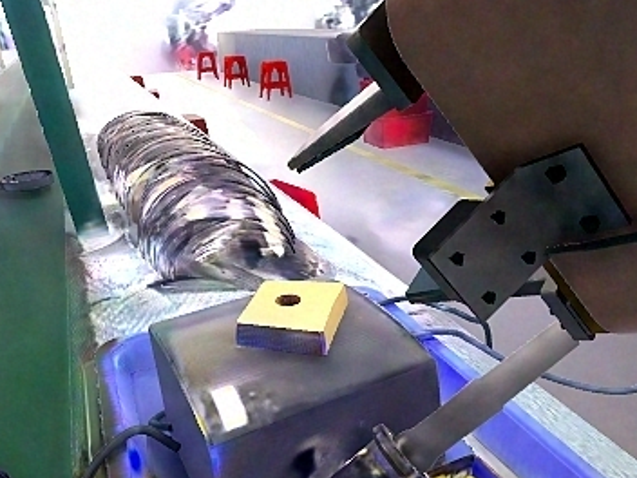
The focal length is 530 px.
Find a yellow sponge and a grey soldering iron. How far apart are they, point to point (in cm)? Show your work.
Yellow sponge: pixel (292, 319), depth ≈ 31.9 cm
Grey soldering iron: pixel (427, 433), depth ≈ 27.0 cm
Difference in the image plane ≈ 8.9 cm
Depth difference = 31.9 - 27.0 = 4.9 cm
Distance = √(difference in the image plane² + depth difference²) = √(8.9² + 4.9²) = 10.2 cm
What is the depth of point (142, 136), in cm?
104.0
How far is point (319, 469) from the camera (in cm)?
30.9
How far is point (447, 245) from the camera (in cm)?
14.5
